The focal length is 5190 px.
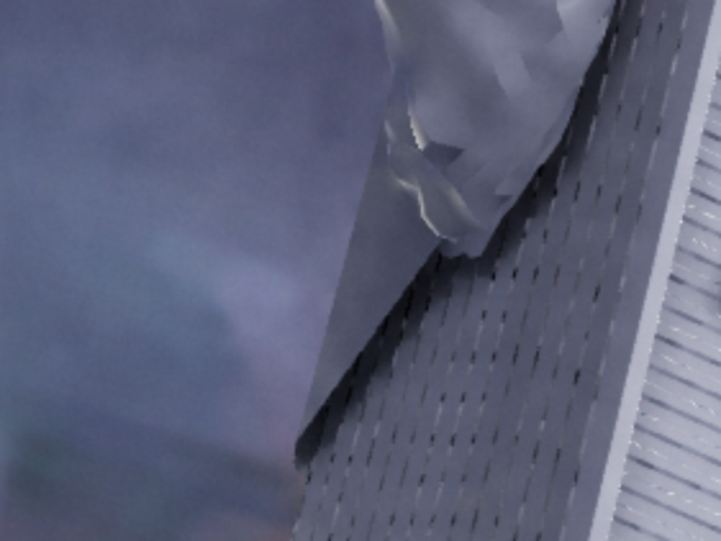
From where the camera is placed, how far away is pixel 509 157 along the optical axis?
57.51 inches

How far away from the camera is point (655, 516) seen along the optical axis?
1346mm

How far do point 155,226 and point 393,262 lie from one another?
663 mm

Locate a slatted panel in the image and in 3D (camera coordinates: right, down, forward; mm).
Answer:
(519, 460), at (43, 51, 1391)

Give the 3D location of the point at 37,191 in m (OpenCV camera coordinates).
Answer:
(-0.135, -0.033, 2.167)

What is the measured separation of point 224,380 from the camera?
2.17 m

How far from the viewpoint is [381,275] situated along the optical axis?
5.045 ft

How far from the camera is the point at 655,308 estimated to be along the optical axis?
1.36 metres

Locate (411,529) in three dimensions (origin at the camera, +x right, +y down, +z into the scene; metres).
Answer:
(0.014, 0.072, 1.449)

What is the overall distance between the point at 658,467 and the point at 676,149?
0.290 ft

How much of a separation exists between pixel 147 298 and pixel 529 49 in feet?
2.41

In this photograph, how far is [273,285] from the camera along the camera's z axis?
2.20 meters

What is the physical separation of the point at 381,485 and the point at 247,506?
66.6 cm

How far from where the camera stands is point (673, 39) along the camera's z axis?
141.8 centimetres

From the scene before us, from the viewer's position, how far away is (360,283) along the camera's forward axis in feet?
5.10
